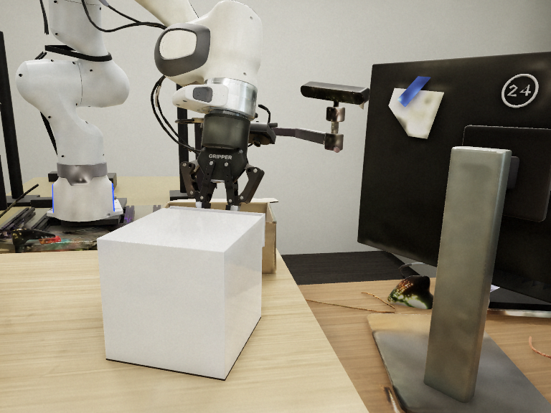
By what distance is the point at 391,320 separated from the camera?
0.830 m

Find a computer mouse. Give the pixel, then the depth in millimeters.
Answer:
(416, 285), 899 millimeters

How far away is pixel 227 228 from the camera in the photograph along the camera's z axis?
0.563 meters

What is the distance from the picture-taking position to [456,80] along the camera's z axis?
63.9cm

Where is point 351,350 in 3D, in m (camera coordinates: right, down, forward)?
(0.133, 0.250, 0.741)

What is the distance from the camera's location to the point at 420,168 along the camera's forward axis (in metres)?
0.690

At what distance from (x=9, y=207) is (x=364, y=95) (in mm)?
915

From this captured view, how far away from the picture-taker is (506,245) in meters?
0.621

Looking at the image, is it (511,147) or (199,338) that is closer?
(199,338)

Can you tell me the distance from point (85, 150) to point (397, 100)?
75.3 centimetres

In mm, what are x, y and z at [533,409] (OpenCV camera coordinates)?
(357, 282, 591)

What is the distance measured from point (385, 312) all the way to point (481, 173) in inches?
16.93

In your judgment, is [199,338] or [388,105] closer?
[199,338]

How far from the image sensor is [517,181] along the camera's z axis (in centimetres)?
56.6

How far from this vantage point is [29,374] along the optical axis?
0.515 meters

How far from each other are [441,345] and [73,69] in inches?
38.14

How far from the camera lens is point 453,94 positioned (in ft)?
2.103

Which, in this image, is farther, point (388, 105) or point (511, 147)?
point (388, 105)
